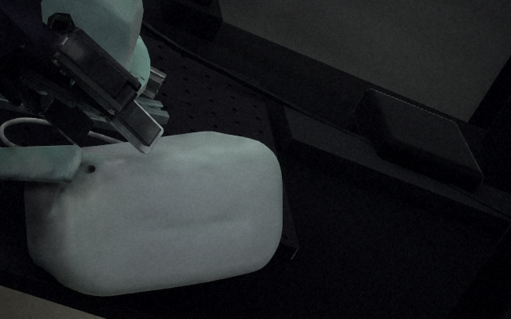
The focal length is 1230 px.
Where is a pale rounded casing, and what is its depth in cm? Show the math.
Position in the image: (160, 202)
Edges: (26, 223), (282, 204)
Apparent span = √((282 - 26)² + (223 - 204)²) = 257 px
Real span ≈ 18.4 cm
Distance from the camera = focal length · real span / apparent span = 1230 · 18.4 / 257 = 88.1 cm
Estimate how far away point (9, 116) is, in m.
0.982
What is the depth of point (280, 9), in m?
2.610
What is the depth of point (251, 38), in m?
1.415
